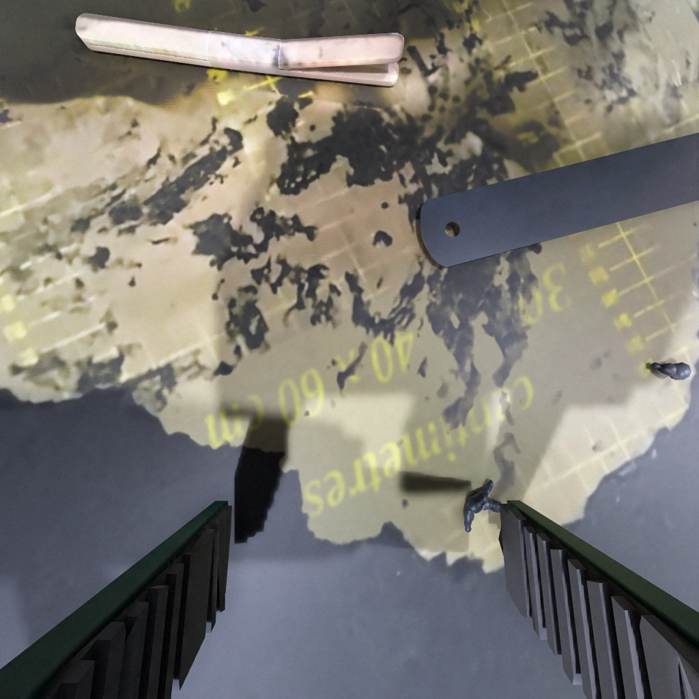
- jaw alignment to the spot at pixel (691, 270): right 128 mm; up 92 mm
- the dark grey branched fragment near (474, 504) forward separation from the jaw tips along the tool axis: 9 mm
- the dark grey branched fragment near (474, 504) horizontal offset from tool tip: right 37 mm
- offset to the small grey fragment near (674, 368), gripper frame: right 112 mm; up 53 mm; forward 8 mm
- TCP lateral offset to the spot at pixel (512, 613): right 52 mm
